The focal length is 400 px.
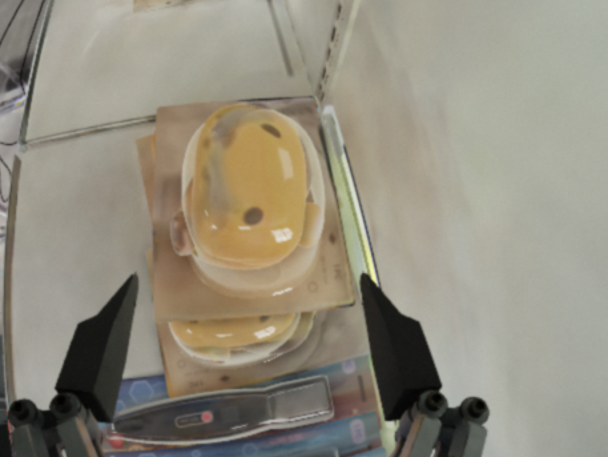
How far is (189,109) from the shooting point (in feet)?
0.91

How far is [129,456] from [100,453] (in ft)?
0.66

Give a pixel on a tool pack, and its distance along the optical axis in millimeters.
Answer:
(232, 417), 243 millimeters

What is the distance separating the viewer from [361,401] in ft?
0.93

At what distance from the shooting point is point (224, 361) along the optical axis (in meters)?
0.25

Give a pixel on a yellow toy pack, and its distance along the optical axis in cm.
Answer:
[244,181], 18.5 cm

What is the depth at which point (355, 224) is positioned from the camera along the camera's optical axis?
0.35 metres

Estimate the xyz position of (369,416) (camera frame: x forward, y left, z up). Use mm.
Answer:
(279, -53, -142)

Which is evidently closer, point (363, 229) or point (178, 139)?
point (178, 139)

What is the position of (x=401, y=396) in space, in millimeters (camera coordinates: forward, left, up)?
(107, -30, -49)

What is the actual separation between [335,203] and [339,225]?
0.02m

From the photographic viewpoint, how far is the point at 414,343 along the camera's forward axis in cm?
12.0

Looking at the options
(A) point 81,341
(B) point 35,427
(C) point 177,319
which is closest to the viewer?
(B) point 35,427

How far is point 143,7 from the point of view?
1.317 ft

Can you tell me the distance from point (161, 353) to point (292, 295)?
12.0 cm

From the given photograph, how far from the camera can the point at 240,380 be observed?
0.28 meters

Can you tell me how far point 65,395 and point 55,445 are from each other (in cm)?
2.3

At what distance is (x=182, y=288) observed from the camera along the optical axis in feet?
0.75

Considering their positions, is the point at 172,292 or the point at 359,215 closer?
the point at 172,292
